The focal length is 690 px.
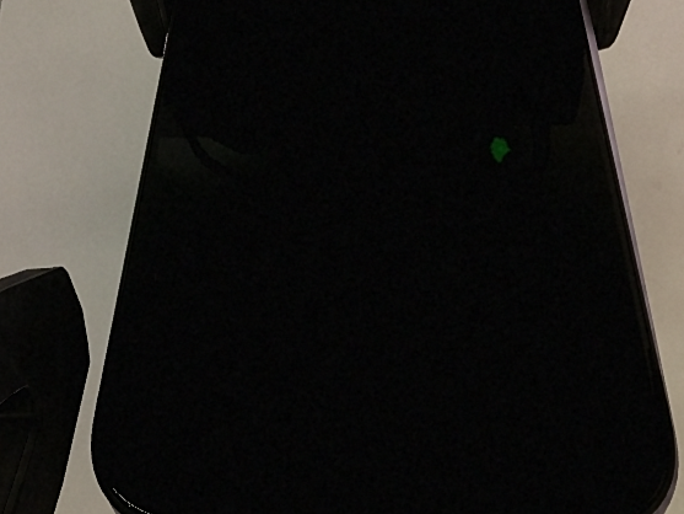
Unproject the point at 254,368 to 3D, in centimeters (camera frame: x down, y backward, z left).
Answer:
(1.4, -8.8, 1.1)

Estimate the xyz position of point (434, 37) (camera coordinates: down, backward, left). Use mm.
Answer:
(-37, -116, -16)

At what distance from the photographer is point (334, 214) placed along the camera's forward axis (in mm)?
99

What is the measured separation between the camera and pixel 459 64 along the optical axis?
113 millimetres

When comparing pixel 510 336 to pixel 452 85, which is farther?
pixel 452 85

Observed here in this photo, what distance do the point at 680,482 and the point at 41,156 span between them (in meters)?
0.361

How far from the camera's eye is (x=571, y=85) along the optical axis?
111mm

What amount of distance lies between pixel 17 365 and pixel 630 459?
70mm

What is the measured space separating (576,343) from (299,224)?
0.041 metres

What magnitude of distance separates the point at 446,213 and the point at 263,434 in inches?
1.58

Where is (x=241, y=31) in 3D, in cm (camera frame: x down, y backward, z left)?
(-3.8, -11.6, 1.7)

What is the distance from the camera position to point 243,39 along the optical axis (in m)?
0.116

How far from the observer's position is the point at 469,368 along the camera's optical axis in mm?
88

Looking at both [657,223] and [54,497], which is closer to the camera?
[54,497]

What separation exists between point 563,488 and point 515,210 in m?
0.039

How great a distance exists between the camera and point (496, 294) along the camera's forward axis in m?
0.093

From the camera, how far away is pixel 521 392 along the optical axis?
0.087 meters

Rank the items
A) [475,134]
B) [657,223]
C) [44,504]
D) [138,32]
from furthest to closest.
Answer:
1. [138,32]
2. [657,223]
3. [475,134]
4. [44,504]

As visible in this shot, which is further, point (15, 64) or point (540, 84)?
point (15, 64)

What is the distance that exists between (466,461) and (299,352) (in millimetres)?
25

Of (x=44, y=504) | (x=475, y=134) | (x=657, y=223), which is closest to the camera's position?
(x=44, y=504)

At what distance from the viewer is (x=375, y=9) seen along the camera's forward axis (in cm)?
11.9

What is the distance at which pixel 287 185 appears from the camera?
0.102m
